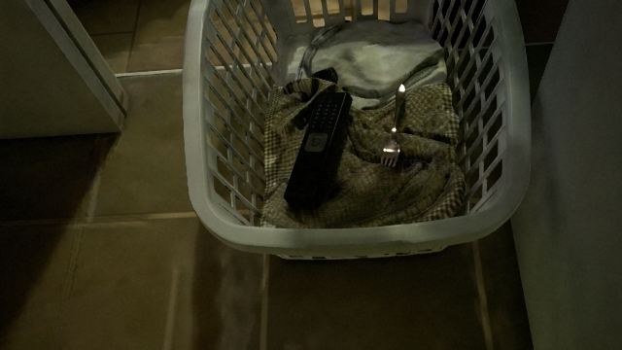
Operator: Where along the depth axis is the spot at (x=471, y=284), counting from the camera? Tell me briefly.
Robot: Around 0.845 metres.
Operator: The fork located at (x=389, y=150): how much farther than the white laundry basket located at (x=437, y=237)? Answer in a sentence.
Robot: Depth difference is 0.219 metres.
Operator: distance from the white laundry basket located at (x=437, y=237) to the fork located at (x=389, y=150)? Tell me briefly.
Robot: Roughly 0.242 metres in a straight line.
